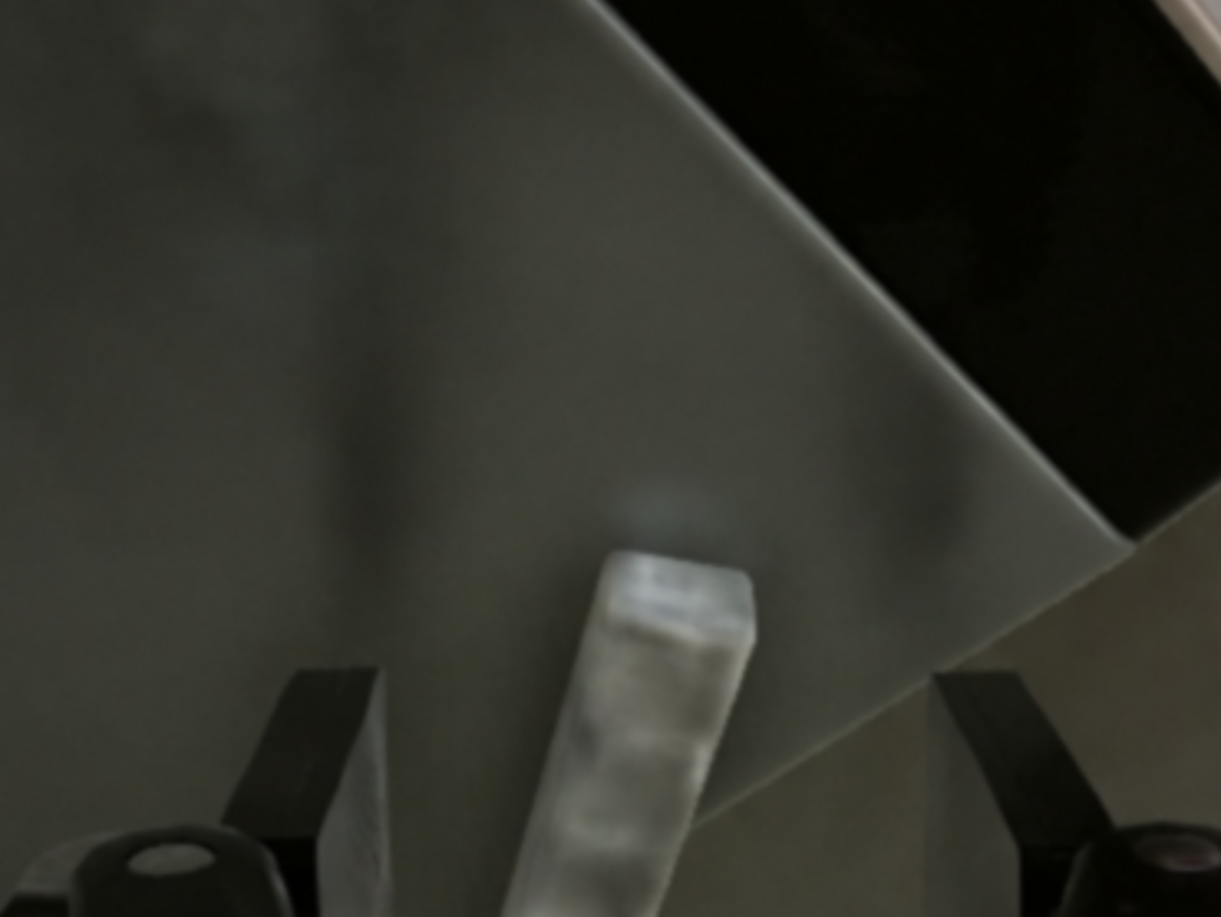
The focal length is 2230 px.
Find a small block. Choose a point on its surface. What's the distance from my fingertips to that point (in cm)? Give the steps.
Where the fingertips would meet: at (659, 781), depth ≈ 17.2 cm
Small block: at (651, 773), depth ≈ 17.7 cm
Ahead = object depth − fingertip depth = 17.7 − 17.2 = 0.5 cm
Right of the fingertips ≈ -0.1 cm
Down from the fingertips ≈ 0.0 cm
Distance = √(ahead² + right² + down²) = √(0.5² + (-0.1)² + 0.0²) = 0.5 cm
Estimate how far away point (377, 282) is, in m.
0.16
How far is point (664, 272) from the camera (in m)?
0.16
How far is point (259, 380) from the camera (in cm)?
16.3
